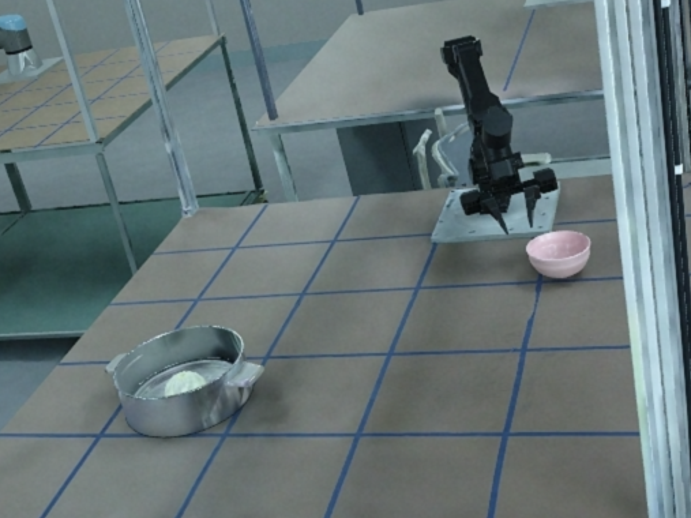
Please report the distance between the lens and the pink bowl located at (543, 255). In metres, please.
2.14 metres
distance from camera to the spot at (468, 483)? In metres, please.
1.60 metres
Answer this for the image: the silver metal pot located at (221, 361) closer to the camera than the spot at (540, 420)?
no
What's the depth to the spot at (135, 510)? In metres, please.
1.70 metres
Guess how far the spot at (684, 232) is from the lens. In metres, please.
1.20 metres
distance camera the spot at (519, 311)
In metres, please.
2.01 metres
